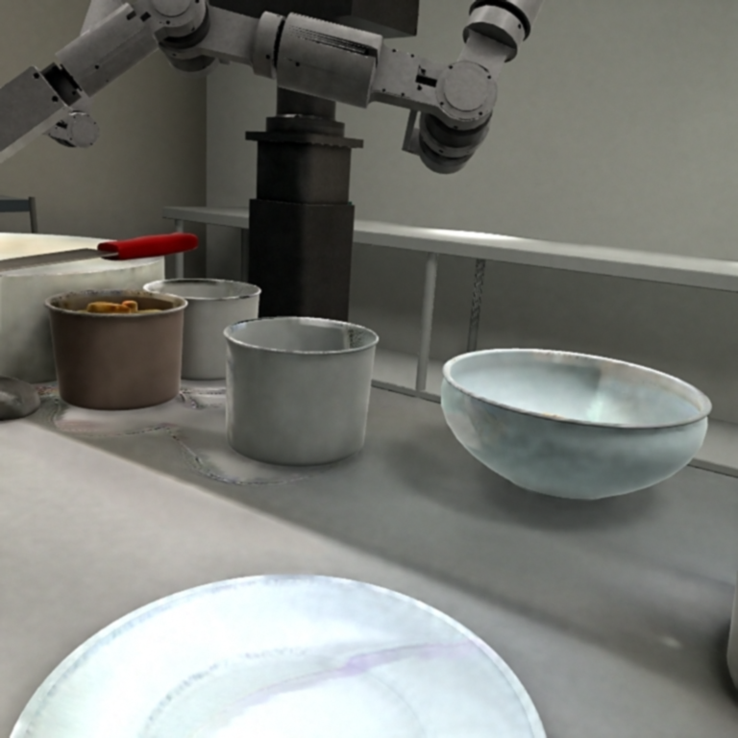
Hey, which is nearer the camera, the steel cup at (x=288, y=409) or the spot at pixel (x=468, y=658)? the spot at pixel (x=468, y=658)
Hey, which is nearer the camera, the spot at pixel (x=21, y=309) or the spot at pixel (x=669, y=691)? the spot at pixel (x=669, y=691)
Hey, which is nearer the camera, the spot at pixel (x=657, y=528) or the spot at pixel (x=261, y=674)? the spot at pixel (x=261, y=674)
